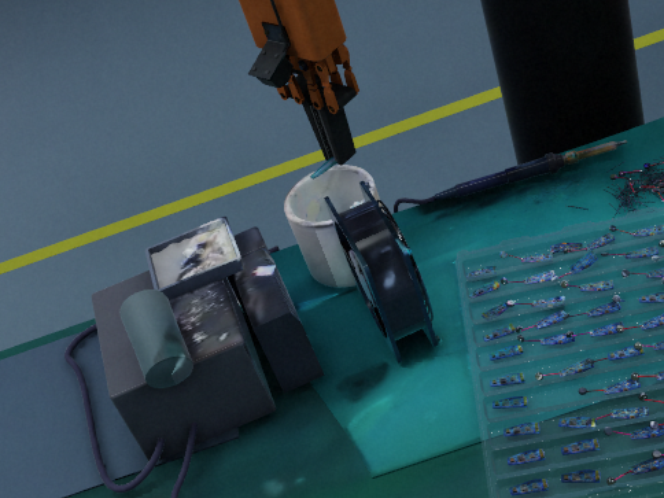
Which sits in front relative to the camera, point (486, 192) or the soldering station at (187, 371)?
the soldering station at (187, 371)
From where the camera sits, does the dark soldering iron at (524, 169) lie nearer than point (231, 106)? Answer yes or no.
yes
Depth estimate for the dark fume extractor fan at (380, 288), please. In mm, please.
933 millimeters
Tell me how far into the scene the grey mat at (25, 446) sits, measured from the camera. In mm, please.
1042 millimeters
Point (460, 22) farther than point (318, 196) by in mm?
1774 millimeters
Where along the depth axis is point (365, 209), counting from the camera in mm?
969 millimeters
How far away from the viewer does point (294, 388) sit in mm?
1002 millimeters
